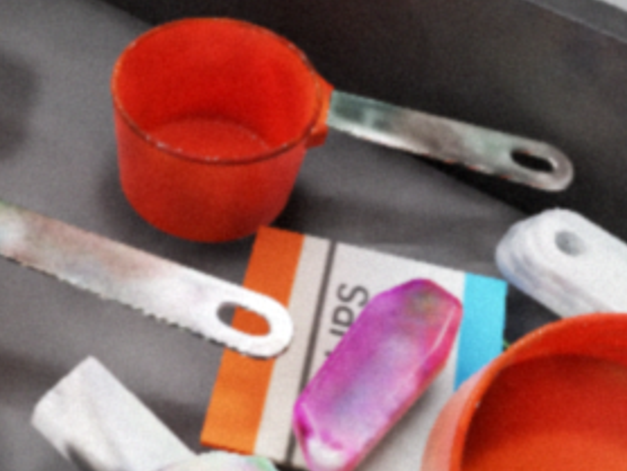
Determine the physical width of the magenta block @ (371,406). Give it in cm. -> 2.1 cm
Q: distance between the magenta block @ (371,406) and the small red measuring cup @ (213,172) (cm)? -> 7.5 cm
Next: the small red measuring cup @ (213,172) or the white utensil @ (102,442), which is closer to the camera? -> The white utensil
